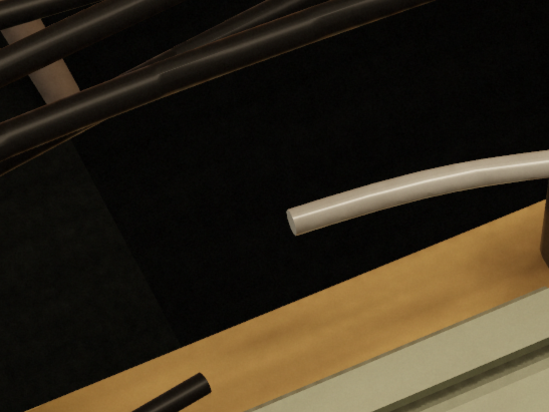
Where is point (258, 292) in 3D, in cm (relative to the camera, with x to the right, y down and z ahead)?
(-1.0, 5.4, 185.1)

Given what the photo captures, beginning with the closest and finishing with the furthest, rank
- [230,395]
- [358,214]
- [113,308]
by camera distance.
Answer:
[358,214], [230,395], [113,308]

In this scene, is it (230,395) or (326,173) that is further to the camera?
(326,173)

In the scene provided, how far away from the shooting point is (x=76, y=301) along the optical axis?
6.059ft

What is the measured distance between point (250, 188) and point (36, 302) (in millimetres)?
156

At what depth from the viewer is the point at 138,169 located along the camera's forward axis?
1898 millimetres

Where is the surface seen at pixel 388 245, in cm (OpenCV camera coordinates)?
(7.2, 2.5, 187.0)

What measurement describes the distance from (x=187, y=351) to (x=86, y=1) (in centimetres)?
20.5

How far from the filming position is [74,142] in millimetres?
1908

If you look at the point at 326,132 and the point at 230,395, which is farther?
the point at 326,132

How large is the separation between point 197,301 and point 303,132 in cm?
14.2

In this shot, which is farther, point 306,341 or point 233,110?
point 233,110

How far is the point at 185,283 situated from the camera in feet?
6.083

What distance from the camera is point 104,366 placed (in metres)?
1.823

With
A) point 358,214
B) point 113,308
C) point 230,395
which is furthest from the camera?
point 113,308

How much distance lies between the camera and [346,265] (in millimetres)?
1862

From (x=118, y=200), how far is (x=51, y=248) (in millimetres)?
54

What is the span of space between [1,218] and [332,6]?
1290 mm

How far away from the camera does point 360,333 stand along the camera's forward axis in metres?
0.809

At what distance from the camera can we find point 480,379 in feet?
2.522

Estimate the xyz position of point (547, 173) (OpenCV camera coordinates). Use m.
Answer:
(0.069, -0.008, 0.752)

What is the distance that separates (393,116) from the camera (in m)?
1.921

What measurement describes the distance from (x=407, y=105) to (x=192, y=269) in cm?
18.5
